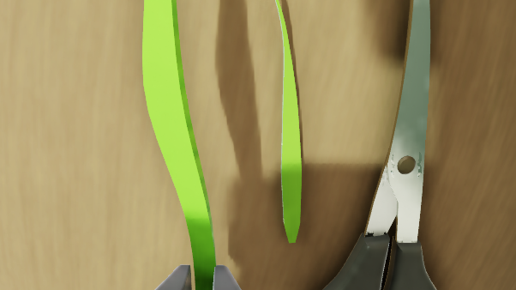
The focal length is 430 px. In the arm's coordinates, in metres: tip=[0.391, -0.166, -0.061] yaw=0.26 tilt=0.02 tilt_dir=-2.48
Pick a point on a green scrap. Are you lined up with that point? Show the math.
Green scrap: at (289, 144)
Where the gripper would land: (208, 230)
Gap right in the picture ≈ 0.023 m
Gap up in the picture ≈ 0.031 m
Picture right, in the arm's axes = (cos(yaw), sin(yaw)) = (cos(0.26), sin(0.26)) = (0.966, 0.257)
Picture up, in the arm's axes = (-sin(yaw), cos(yaw)) = (-0.257, 0.966)
Move = gap right × picture right + gap up × picture up = 0.023 × (0.966, 0.257) + 0.031 × (-0.257, 0.966) = (0.014, 0.036) m
Target = tip + move = (0.391, -0.166) + (0.014, 0.036) = (0.405, -0.130) m
Length of the move = √(0.014² + 0.036²) = 0.039 m
Lined up (within 0.02 m)? 0.039 ≥ 0.02, so no
